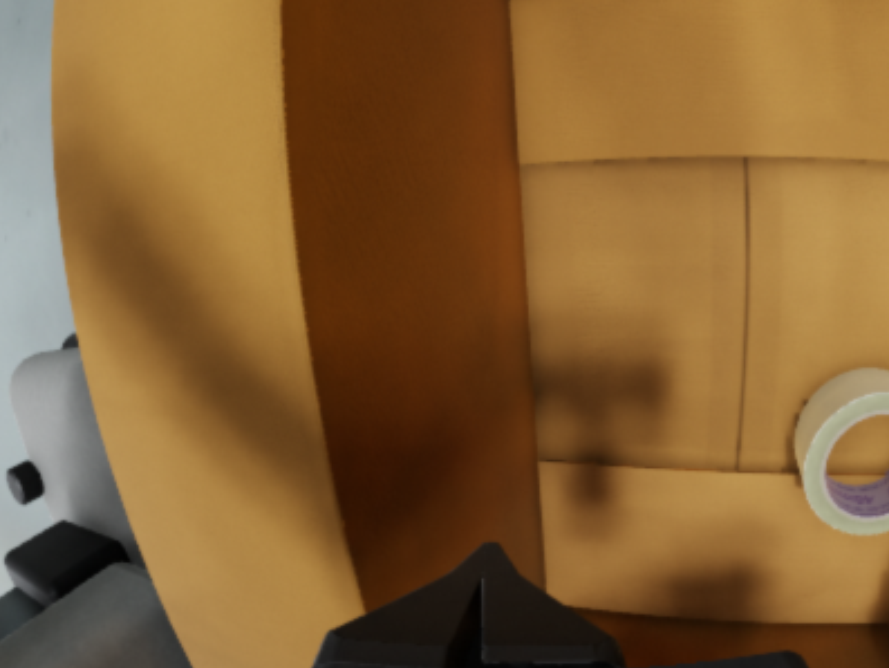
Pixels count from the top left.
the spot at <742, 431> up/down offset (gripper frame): Down: 6.4 centimetres
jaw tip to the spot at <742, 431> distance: 30.4 centimetres
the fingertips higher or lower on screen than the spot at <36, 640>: Higher
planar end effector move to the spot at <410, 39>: Left: 4.2 centimetres, then up: 17.3 centimetres
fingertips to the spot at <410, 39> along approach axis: 13.7 centimetres
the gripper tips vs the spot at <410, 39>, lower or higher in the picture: Lower
